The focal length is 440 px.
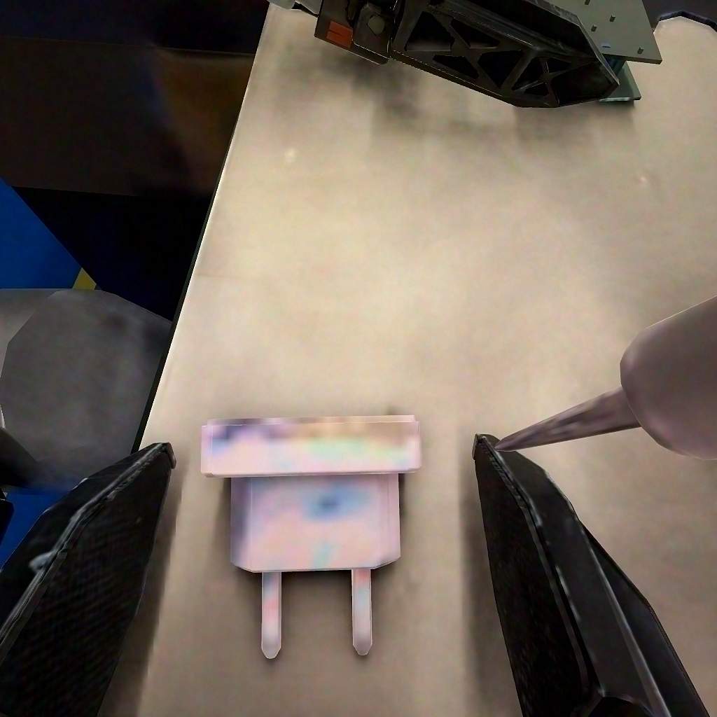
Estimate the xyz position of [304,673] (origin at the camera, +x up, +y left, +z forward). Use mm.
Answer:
(-65, 11, 90)

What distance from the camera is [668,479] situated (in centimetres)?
10.9

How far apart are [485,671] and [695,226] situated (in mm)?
151

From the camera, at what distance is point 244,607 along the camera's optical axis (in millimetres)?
95

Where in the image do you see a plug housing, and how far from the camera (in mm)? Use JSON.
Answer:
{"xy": [299, 519], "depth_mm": 86}

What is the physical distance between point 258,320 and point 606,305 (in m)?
0.105

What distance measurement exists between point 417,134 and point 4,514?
22.5 centimetres

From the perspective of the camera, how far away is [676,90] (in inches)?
7.05

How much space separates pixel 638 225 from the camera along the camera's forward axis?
14.6 cm

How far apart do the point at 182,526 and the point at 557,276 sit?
0.416ft

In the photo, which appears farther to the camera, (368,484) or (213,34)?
(213,34)

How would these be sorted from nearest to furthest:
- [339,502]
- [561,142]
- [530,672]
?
[530,672], [339,502], [561,142]

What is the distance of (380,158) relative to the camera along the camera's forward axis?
15.8 centimetres

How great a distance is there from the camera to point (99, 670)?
6.9 centimetres

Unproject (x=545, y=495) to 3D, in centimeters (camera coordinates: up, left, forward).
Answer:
(-2.2, -3.0, 6.9)

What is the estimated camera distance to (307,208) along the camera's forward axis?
14.7 cm

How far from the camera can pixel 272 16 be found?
197 mm

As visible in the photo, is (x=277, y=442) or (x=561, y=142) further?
(x=561, y=142)
